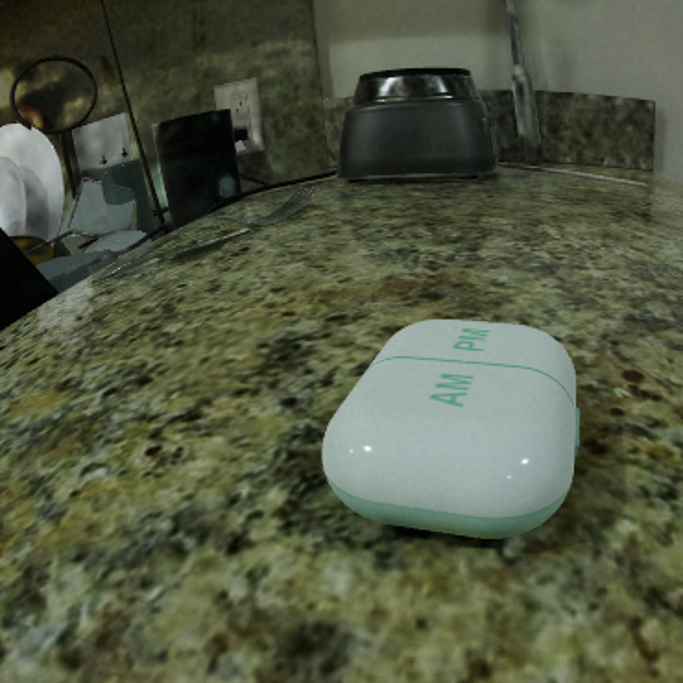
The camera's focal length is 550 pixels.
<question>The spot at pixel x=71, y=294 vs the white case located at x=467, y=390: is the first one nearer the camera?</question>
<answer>No.</answer>
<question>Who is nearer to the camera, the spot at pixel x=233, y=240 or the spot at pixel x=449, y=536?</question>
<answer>The spot at pixel x=449, y=536.</answer>
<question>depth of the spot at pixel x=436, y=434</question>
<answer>8.2 cm.</answer>
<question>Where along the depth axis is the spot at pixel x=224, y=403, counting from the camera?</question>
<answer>14.6 cm.</answer>
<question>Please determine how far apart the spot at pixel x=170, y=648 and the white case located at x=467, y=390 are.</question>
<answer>6.5 cm.</answer>
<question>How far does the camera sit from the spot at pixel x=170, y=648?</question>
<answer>7.3 cm.</answer>
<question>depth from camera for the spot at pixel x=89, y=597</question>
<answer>8.5 cm.</answer>
